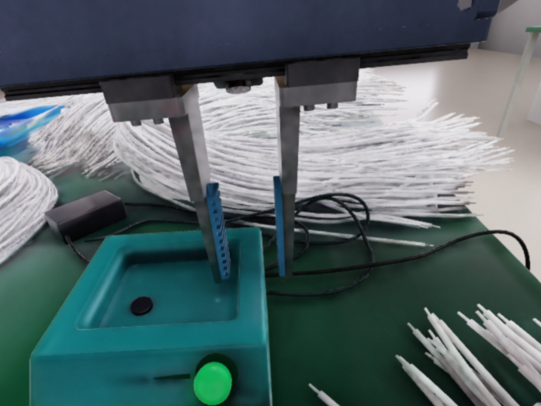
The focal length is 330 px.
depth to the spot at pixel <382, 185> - 34 centimeters
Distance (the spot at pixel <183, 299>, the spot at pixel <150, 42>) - 12 centimeters
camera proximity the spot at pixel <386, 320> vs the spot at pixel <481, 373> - The spot at pixel <481, 373>
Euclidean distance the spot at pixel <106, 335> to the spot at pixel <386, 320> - 17 centimeters
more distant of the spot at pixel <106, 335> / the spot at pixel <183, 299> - The spot at pixel <183, 299>
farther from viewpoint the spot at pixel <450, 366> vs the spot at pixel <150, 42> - The spot at pixel <450, 366>
